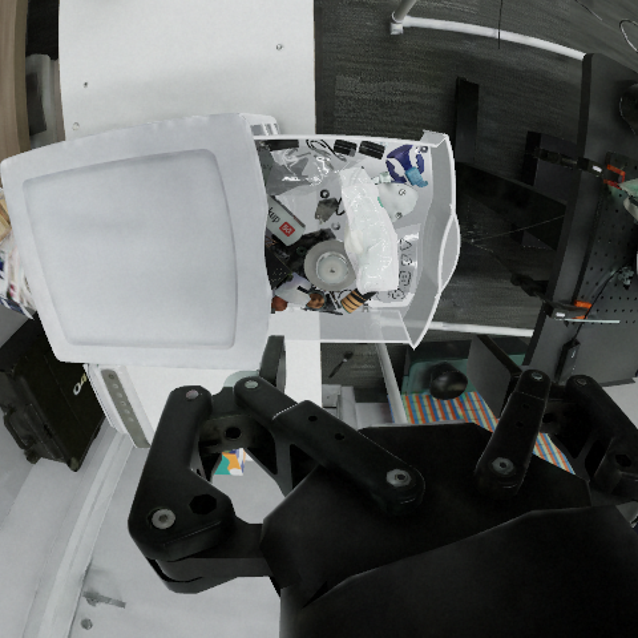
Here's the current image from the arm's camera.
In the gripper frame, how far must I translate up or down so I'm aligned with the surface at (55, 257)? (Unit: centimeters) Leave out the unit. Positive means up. +3.6
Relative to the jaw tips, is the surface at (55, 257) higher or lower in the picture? higher
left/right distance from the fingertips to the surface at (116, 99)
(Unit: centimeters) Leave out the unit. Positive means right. -24.6
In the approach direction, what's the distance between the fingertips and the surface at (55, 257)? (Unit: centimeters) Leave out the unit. 6.7
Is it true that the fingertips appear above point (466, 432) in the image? yes
